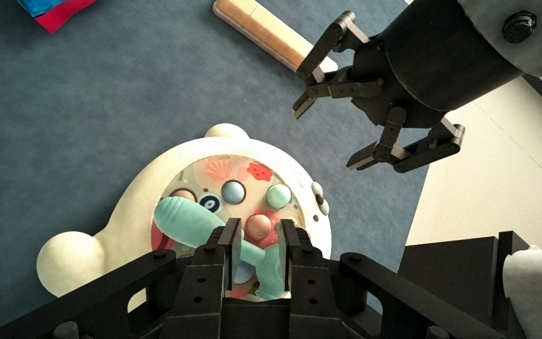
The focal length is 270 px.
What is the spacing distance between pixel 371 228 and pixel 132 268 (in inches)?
13.02

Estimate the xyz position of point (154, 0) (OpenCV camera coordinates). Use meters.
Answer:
(-0.146, -0.212, 0.344)

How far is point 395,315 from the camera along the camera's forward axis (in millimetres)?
85

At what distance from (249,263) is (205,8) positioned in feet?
1.12

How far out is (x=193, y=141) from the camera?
26.4 centimetres

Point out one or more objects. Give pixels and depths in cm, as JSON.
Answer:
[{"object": "toy hammer", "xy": [171, 211], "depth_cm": 19.1}]

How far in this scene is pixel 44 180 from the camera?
0.24m

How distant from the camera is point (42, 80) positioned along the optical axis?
261 mm

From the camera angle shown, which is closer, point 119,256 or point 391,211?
point 119,256

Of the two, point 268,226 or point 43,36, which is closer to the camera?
point 268,226

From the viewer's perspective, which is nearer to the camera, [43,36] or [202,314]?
[202,314]

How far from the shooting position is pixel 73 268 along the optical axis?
18.1 cm

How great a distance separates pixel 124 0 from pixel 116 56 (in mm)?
82

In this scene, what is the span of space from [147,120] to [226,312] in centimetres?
26.0

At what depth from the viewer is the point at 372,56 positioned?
0.20 m

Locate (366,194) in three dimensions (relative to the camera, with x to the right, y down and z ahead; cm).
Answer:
(13.4, 3.5, 38.4)

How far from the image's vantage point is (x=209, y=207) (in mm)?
238

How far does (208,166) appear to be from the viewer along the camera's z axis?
250 mm
